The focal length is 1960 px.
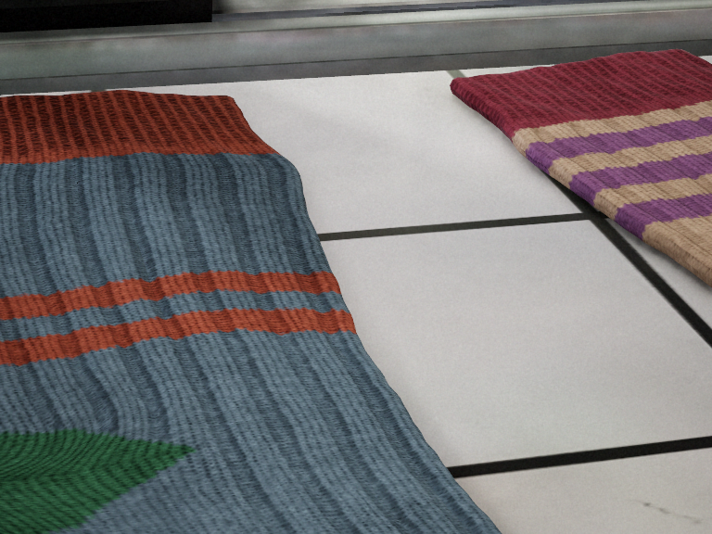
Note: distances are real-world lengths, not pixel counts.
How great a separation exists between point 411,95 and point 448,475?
0.647ft

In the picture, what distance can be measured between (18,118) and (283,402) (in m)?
0.15

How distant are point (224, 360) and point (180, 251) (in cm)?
4.8

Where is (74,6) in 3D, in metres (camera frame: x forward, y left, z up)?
(0.561, 0.081, 0.075)

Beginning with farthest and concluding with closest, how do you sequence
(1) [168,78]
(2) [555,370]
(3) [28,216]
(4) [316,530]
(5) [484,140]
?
1. (1) [168,78]
2. (5) [484,140]
3. (3) [28,216]
4. (2) [555,370]
5. (4) [316,530]

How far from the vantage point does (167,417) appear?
14.09 inches

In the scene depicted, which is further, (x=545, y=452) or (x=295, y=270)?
(x=295, y=270)

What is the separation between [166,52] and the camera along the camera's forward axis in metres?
0.56

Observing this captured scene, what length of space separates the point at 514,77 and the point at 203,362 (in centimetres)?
18.3

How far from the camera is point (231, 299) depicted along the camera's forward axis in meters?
0.40

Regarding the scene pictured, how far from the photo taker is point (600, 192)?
18.20 inches

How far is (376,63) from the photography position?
59.5 centimetres

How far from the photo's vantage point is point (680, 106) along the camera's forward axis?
0.52 meters

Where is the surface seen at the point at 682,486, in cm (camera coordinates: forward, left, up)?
(35.8, -6.0, -4.0)

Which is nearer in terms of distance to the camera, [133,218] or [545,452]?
[545,452]

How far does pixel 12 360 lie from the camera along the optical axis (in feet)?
1.23

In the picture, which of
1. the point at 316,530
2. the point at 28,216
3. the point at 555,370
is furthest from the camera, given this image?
the point at 28,216

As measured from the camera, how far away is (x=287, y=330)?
39.1 centimetres

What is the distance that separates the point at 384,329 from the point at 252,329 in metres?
0.03

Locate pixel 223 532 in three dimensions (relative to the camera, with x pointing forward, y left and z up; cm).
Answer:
(32.6, 2.2, -4.4)

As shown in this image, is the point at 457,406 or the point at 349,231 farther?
the point at 349,231

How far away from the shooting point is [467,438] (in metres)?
0.37

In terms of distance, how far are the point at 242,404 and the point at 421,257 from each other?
8.7 cm
